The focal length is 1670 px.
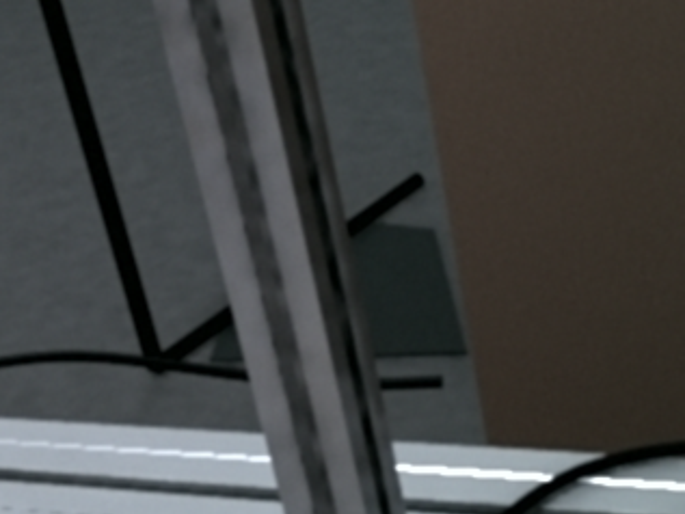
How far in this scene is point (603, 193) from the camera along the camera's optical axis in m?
1.69

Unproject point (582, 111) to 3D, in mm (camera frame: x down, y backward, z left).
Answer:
(-142, -1655, -235)

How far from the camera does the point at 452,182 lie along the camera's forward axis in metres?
1.75

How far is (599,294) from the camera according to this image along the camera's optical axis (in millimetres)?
1755

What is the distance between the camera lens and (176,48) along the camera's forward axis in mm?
458

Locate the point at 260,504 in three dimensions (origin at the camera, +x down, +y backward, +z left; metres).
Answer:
(0.099, -0.667, 0.033)

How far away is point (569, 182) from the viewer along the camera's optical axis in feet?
5.58

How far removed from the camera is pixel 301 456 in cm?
52.2

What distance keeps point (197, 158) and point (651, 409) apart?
1.40 meters

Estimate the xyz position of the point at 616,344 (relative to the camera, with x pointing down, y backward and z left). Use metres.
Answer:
(0.093, -1.778, -0.292)

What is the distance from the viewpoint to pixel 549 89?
5.432 feet

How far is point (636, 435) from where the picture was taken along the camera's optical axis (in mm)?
1829

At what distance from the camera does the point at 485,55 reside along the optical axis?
1662mm
